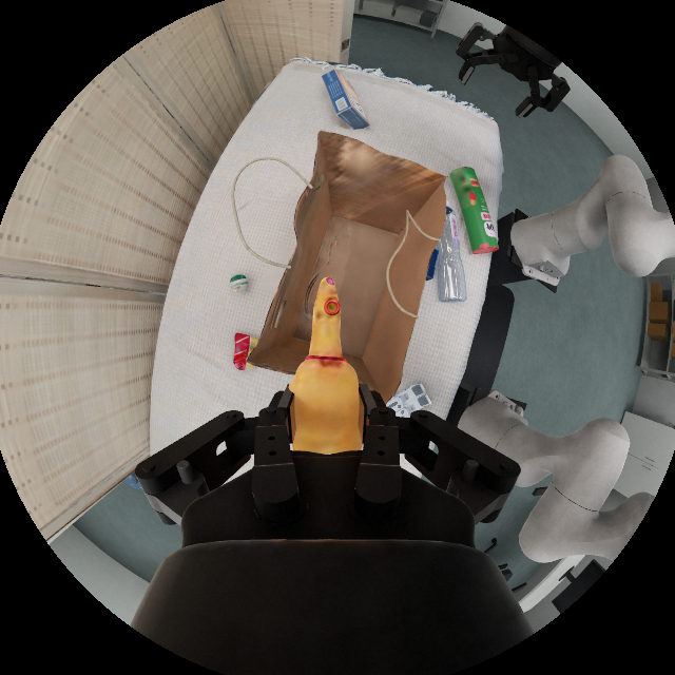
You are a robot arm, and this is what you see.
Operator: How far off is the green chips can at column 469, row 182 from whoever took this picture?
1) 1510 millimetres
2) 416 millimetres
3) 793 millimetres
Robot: 2
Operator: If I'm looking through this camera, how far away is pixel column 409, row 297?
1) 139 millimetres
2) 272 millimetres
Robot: 2
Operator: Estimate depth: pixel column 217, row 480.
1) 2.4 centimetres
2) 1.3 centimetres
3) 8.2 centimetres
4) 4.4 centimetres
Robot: 3
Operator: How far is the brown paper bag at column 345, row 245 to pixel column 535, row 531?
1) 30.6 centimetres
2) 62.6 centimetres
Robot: 2
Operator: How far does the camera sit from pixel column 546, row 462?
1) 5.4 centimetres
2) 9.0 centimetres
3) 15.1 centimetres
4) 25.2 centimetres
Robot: 4
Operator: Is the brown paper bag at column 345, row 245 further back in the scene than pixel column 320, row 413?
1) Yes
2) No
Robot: 1
